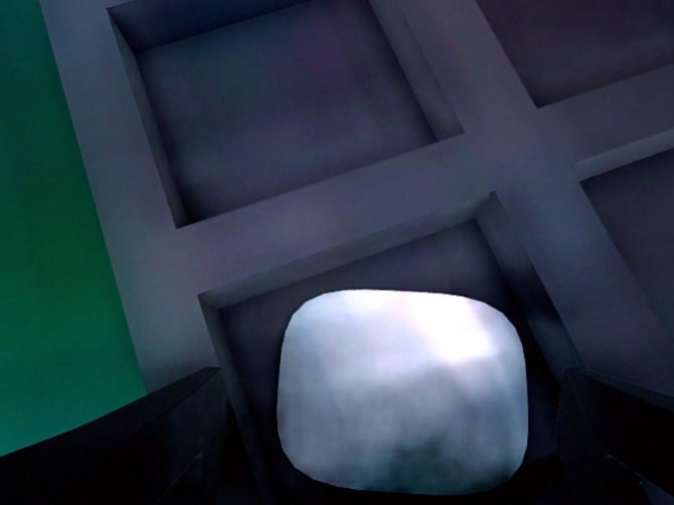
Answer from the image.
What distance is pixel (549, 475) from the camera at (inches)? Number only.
4.1
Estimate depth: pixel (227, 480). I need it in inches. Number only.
3.5
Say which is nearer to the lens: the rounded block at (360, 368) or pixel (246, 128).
rounded block at (360, 368)
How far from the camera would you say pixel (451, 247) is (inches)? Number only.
4.7
